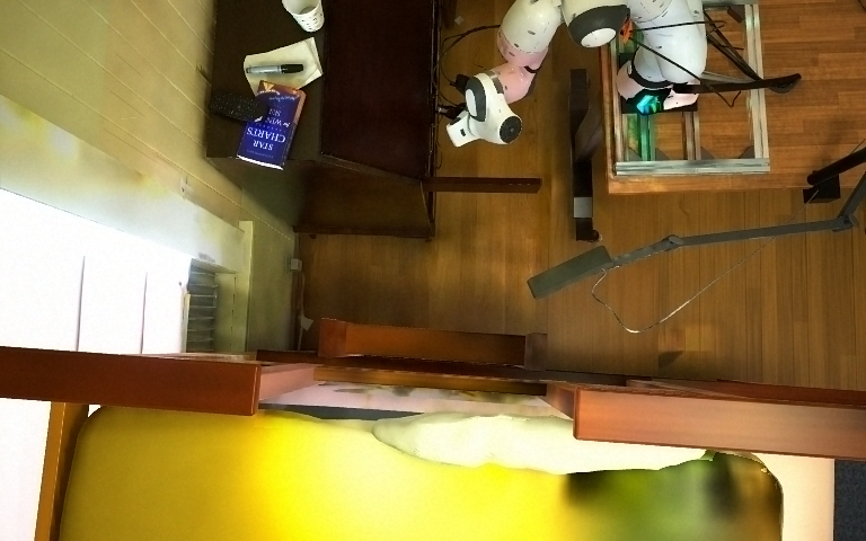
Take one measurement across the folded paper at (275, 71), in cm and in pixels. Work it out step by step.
True span ~ 18.0 cm
Edges: (247, 79), (319, 59)
Span in pixels = sqrt((319 - 247)**2 + (79 - 59)**2) = 75 px
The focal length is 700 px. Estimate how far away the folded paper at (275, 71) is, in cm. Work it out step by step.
Distance = focal length * true span / span in pixels = 700 * 18.0 / 75 = 168.0 cm
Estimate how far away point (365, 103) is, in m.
1.774
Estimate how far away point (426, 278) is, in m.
2.696
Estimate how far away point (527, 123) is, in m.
2.751
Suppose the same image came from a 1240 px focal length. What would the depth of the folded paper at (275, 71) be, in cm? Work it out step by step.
Distance = focal length * true span / span in pixels = 1240 * 18.0 / 75 = 297.6 cm
